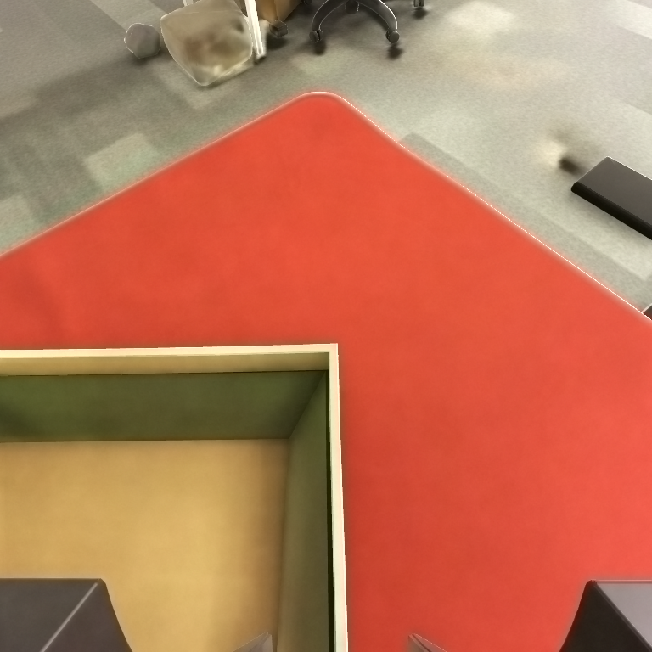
Relative to the camera, pixel column 648, row 298 sits at a depth of 112.0 cm.
The distance between the lens and pixel column 146, row 578 is 20.7 cm.
Comparing pixel column 503, row 202 with pixel column 86, row 534, the nearer to the camera is pixel column 86, row 534.
The picture puts pixel column 535, row 260 at a depth of 29.7 cm.
Pixel column 503, row 202 lies at a distance from pixel column 648, row 298 of about 52.6 cm.
Along the camera's viewing axis, pixel column 572, row 328 is 26.8 cm out.
